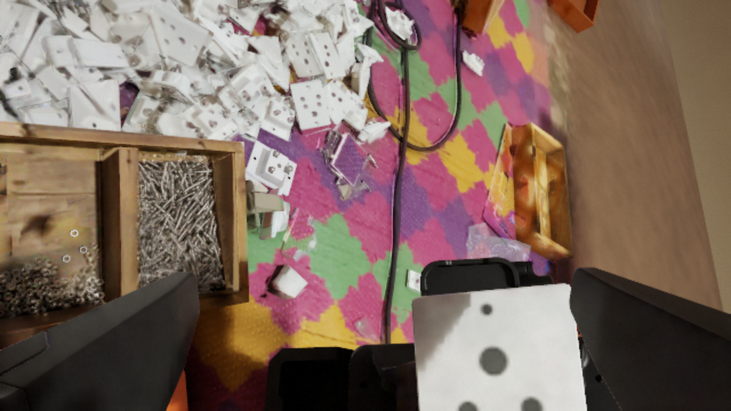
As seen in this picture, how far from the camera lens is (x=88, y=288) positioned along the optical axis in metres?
0.400

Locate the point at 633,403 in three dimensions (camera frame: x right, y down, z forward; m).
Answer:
(0.049, 0.037, 0.092)

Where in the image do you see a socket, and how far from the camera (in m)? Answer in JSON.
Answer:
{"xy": [314, 106], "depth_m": 0.592}

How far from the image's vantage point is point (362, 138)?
664mm

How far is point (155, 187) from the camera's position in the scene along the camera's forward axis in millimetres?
435

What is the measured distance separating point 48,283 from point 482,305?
370mm

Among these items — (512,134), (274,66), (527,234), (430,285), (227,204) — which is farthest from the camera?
(512,134)

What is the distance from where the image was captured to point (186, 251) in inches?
17.38

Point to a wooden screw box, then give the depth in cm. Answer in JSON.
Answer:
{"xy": [71, 162], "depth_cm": 39.4}

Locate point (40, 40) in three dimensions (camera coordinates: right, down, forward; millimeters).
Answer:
(-262, -133, 402)

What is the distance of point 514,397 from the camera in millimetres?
129

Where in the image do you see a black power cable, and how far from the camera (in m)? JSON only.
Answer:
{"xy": [394, 249], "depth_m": 0.666}

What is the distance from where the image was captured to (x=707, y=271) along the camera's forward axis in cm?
169.7

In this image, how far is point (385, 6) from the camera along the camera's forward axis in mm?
786

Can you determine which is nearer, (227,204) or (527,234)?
(227,204)

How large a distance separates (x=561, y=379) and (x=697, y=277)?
1.794m

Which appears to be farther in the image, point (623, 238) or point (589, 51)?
point (589, 51)

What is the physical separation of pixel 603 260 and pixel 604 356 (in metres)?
1.153

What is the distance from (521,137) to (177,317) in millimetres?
934

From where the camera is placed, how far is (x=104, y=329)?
0.076 metres
